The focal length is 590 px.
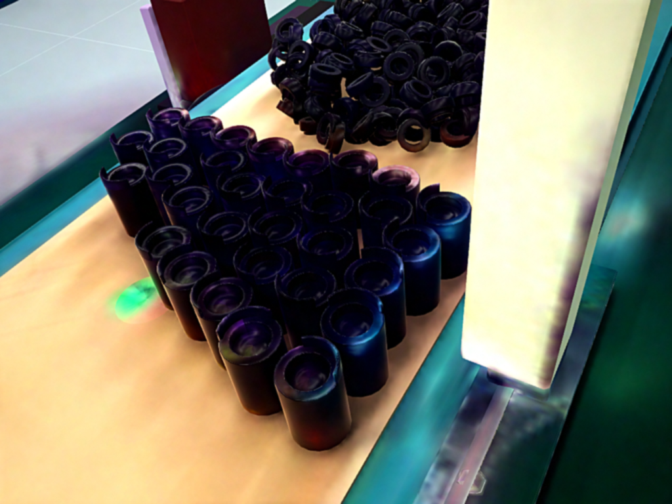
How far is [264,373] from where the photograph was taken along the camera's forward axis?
10.72 inches

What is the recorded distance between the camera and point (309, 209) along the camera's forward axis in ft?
1.129

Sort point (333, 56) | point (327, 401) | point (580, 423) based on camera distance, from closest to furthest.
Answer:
point (327, 401) → point (580, 423) → point (333, 56)

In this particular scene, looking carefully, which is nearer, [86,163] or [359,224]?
[359,224]

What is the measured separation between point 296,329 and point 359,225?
0.362 ft

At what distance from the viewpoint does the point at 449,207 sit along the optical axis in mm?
341

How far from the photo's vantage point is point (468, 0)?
0.545m

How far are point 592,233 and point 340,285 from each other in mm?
143

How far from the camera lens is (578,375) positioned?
28.9 centimetres

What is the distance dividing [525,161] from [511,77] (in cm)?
3.0

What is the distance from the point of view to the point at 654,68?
50.4 cm

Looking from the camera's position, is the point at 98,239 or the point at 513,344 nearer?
the point at 513,344

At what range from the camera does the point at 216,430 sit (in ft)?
0.964

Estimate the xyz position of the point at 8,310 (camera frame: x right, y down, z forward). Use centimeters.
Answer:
(-20.7, 3.7, 37.4)

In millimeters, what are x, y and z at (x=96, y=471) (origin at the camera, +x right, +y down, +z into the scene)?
(-115, 106, 285)

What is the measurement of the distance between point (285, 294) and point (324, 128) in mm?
202

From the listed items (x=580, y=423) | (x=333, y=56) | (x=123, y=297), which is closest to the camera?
(x=580, y=423)

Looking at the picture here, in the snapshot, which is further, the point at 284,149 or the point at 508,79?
the point at 284,149

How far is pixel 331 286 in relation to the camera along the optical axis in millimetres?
297

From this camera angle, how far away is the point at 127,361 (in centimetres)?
33.3

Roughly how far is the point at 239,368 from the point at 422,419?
0.093 meters

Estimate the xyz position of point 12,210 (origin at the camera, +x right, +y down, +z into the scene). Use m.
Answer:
(-0.957, -0.123, 1.749)

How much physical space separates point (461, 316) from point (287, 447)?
120 mm
